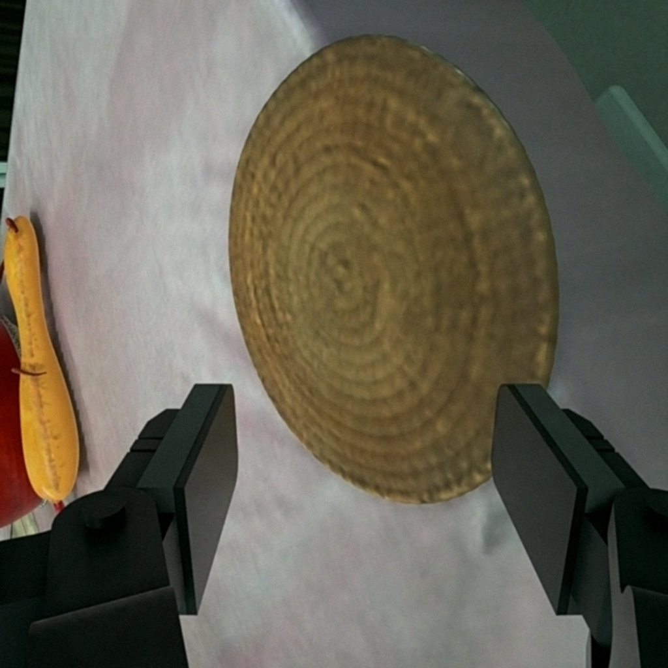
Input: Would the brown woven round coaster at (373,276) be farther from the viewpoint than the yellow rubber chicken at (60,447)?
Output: No
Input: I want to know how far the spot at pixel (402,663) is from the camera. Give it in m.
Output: The z-distance from the camera to the spot at pixel (402,663) is 0.226 m.
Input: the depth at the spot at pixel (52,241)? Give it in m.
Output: The spot at pixel (52,241) is at a depth of 0.478 m.
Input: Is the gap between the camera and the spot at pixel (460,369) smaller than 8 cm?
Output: No
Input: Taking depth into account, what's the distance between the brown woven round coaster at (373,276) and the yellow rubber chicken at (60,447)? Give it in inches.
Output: In the real scene, the brown woven round coaster at (373,276) and the yellow rubber chicken at (60,447) are separated by 15.8 in, point to point.
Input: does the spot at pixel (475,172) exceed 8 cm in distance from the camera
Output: Yes
